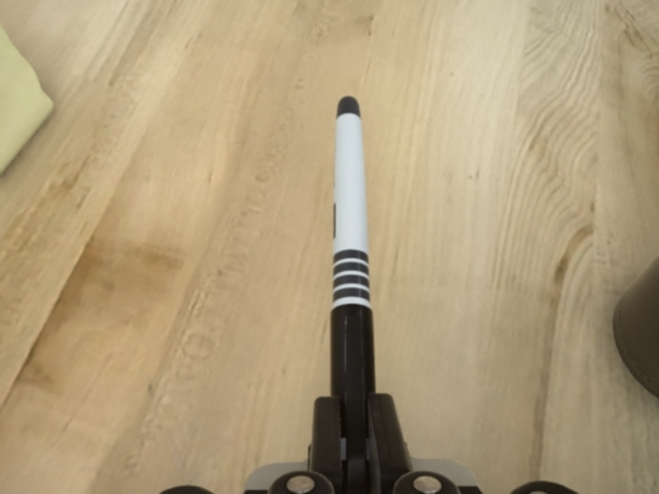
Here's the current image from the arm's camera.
What distance separates the black white stick @ <349, 142> from the camera? 18.7 centimetres
Please tell me whether point <363, 330> or point <545, 73> is farther from the camera. Point <545, 73>
Roughly how far is the black white stick @ <349, 142> from point <545, 73> in the actual scene? 16.7 centimetres
